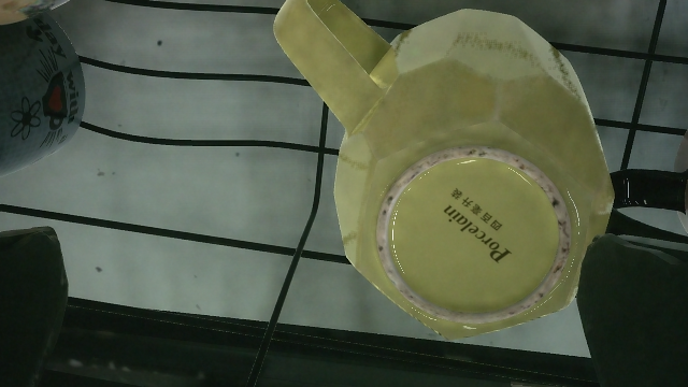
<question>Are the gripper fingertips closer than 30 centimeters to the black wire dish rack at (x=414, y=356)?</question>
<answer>yes</answer>
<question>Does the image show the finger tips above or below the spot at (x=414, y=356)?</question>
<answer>above</answer>
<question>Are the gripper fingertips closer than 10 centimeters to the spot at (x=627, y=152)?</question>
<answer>no</answer>
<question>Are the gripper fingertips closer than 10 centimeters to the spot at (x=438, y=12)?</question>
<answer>no</answer>
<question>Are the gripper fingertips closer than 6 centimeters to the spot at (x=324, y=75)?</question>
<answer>no</answer>
